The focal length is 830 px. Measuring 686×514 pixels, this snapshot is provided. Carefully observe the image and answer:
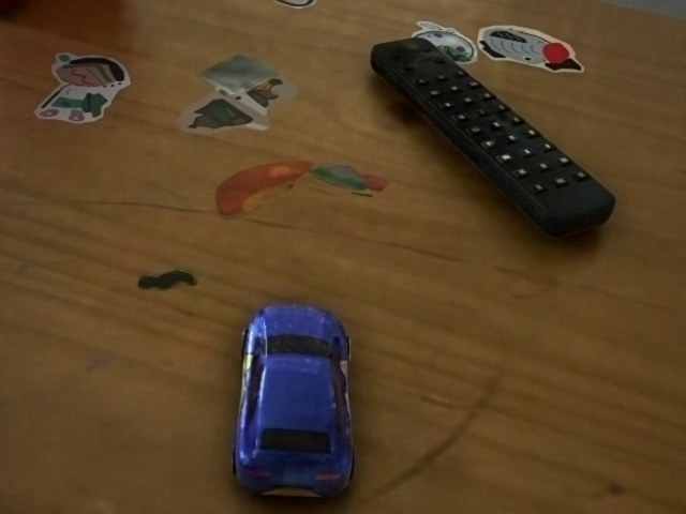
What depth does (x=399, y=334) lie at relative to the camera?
293 mm

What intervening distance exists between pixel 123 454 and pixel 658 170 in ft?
0.894

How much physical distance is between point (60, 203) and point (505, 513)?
20.6cm

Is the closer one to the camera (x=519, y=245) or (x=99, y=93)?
(x=519, y=245)

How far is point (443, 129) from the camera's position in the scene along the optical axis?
38.1cm

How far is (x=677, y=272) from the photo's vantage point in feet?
1.089

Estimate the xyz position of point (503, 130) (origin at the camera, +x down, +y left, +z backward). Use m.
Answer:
(-0.057, -0.072, -0.372)

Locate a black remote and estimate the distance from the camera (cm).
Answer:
[562, 183], 34.3 cm

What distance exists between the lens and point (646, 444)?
266 mm

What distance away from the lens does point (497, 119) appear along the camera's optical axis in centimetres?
37.9

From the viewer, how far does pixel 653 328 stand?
0.307 m

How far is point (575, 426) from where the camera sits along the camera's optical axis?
0.269m

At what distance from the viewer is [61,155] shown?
35.4 cm

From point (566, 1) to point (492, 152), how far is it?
8.34 inches

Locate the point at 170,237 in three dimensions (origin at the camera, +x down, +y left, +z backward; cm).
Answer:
(-0.8, 6.7, -32.1)

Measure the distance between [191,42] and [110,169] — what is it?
118 millimetres

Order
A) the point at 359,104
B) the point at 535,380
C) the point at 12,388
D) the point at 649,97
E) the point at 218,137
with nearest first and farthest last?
the point at 12,388, the point at 535,380, the point at 218,137, the point at 359,104, the point at 649,97

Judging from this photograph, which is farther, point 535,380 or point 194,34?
point 194,34
